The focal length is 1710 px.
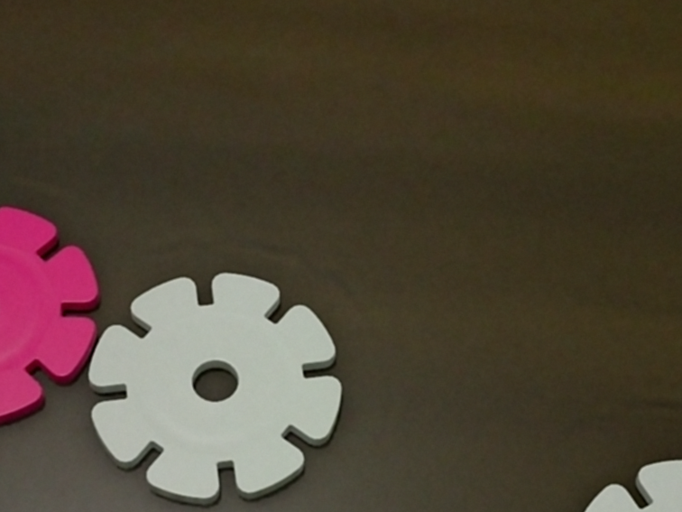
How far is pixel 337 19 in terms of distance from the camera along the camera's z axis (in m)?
0.254

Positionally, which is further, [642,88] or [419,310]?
[642,88]

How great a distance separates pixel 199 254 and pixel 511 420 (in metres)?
0.048

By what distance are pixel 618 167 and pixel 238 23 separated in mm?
60

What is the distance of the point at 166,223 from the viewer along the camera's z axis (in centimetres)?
23.4

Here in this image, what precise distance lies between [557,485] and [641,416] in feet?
0.050

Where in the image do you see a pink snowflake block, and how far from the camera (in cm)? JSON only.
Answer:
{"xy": [64, 341], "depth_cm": 22.1}

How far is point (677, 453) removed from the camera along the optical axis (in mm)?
219

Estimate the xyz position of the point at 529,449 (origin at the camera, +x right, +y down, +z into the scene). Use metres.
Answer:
(0.024, 0.025, 0.218)

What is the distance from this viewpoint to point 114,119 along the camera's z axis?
243 millimetres

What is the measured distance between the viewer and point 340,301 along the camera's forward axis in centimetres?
22.9

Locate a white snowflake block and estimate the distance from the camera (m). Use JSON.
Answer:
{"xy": [250, 415], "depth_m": 0.216}

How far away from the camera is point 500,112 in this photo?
0.246 metres

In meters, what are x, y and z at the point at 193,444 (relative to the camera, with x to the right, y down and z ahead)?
(-0.018, 0.023, 0.214)

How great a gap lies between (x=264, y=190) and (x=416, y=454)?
45 mm

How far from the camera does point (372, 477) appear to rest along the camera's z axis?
0.215 m

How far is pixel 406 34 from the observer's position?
253 millimetres
